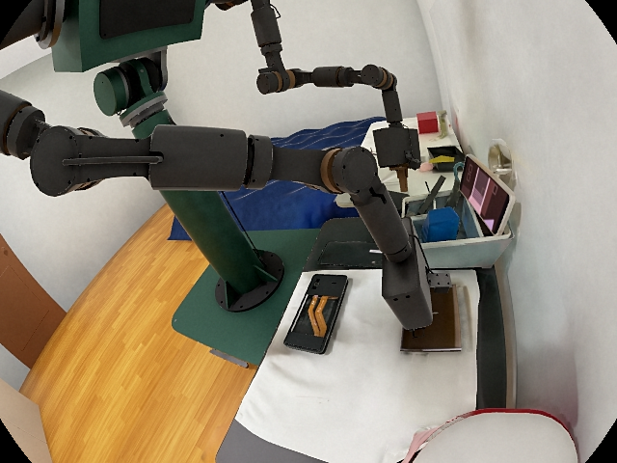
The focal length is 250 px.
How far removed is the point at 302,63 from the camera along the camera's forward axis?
6.259 ft

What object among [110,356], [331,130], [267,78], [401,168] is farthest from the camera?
[331,130]

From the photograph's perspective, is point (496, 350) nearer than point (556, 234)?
No

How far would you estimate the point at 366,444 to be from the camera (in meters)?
0.258

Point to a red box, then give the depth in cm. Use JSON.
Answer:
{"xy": [426, 125], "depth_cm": 95.9}

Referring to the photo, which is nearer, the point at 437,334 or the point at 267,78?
the point at 437,334

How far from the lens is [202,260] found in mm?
1446

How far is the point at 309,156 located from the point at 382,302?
12.62 inches

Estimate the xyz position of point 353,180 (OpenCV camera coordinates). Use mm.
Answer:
(45, -51, 244)

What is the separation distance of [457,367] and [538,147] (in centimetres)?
34.3

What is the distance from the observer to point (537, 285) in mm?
240

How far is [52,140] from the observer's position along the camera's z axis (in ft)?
0.405

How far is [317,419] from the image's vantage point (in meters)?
0.313

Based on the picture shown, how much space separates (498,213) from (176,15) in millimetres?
728

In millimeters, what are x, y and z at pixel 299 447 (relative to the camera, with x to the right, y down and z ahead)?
(-14, 331, 281)

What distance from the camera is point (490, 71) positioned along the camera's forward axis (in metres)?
0.336

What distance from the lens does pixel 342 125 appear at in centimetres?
203.6

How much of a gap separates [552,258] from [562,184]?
92mm
